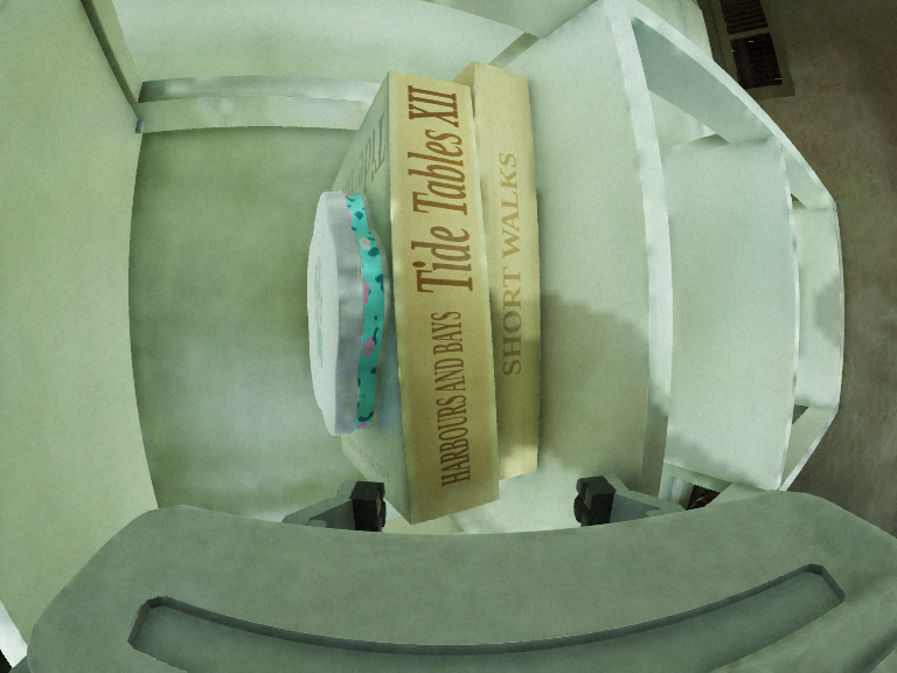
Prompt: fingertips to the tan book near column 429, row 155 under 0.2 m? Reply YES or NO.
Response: YES

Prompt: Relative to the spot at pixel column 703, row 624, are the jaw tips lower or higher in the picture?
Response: higher

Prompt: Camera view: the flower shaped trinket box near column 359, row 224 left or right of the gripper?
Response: left

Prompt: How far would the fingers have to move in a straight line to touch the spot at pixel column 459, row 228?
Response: about 0.104 m

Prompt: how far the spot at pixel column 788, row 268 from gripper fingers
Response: about 0.292 m

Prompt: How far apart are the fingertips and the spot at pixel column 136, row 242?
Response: about 0.274 m

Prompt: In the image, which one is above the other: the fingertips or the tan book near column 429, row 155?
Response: the tan book near column 429, row 155

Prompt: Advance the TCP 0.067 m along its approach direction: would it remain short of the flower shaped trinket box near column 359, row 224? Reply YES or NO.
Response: NO

